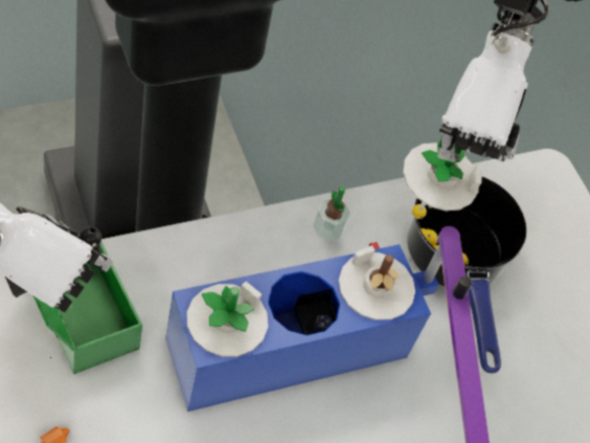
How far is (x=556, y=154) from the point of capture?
6.070 ft

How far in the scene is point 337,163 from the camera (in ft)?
8.897

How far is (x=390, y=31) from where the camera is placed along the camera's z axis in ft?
9.868

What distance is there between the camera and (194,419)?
4.818ft

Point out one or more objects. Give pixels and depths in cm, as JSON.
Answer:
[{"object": "green plant", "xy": [237, 330], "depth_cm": 140.2}, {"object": "blue box", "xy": [289, 348], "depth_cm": 140.9}]

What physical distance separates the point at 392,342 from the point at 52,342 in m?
0.465

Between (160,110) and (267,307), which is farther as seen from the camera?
(160,110)

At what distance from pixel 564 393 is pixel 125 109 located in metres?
0.928

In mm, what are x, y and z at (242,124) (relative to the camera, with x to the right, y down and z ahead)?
(-132, -244, 2731)

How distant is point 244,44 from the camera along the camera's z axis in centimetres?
162.3

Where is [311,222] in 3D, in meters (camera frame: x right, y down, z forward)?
(0.025, 0.002, 1.683)

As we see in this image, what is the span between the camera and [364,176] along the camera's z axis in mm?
2704

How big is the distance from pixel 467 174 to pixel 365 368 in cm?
31.8

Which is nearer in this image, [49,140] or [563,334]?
[563,334]

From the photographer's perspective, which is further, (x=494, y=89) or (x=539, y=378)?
(x=539, y=378)

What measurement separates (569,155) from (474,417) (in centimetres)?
171.1

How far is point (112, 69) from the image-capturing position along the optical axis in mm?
1891

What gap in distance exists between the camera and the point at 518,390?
1579 mm
